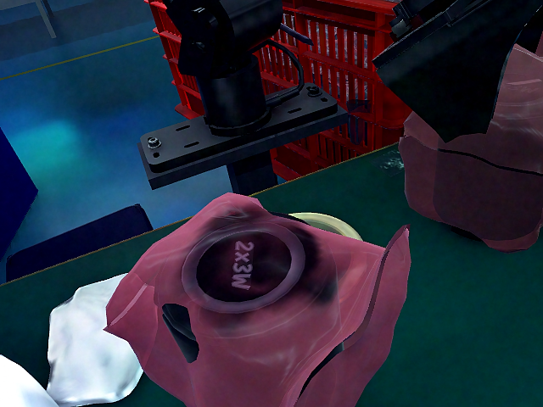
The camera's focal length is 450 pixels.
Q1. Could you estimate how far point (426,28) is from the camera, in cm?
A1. Estimated at 22.2 cm.

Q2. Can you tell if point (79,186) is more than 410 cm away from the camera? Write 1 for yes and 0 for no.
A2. 0

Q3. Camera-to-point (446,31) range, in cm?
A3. I'd say 21.7 cm.

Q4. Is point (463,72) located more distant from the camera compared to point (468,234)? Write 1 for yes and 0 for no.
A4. 0

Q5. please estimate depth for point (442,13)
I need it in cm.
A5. Somewhere near 21.3 cm.

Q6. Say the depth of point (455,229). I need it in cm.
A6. About 32.1 cm from the camera.

